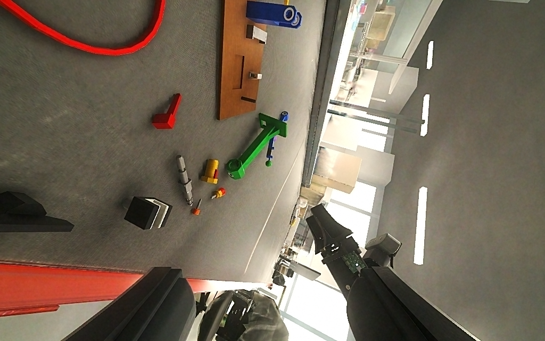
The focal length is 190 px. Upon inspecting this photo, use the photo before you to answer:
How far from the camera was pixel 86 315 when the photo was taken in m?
1.09

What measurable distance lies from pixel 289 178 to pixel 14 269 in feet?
3.56

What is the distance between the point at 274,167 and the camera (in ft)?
2.50

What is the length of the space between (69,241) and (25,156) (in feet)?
0.29

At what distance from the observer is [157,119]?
0.21 m

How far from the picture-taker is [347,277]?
0.32 meters

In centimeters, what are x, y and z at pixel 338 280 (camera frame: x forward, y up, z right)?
(32.6, -18.6, 11.2)

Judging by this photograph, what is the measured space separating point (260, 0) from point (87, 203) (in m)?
0.39

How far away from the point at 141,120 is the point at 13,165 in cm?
9.7

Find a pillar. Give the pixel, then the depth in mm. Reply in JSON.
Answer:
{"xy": [272, 129], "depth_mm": 467}

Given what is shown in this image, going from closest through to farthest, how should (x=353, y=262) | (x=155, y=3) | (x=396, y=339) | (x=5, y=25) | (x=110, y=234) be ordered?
(x=396, y=339), (x=5, y=25), (x=155, y=3), (x=110, y=234), (x=353, y=262)

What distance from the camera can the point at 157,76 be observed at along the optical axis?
207 mm

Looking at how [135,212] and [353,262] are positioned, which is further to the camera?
[353,262]

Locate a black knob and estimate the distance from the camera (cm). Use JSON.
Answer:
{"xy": [20, 218], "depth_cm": 12.2}

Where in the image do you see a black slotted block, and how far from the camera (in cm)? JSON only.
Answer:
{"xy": [141, 213], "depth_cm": 20.0}

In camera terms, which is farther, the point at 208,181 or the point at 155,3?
the point at 208,181

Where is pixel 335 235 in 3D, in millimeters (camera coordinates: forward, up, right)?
(334, -113, 109)

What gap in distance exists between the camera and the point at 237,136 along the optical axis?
410mm

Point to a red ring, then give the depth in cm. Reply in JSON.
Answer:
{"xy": [141, 43], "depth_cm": 17.4}

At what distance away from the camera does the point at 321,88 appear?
96.6cm

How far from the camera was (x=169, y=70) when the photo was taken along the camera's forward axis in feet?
0.71
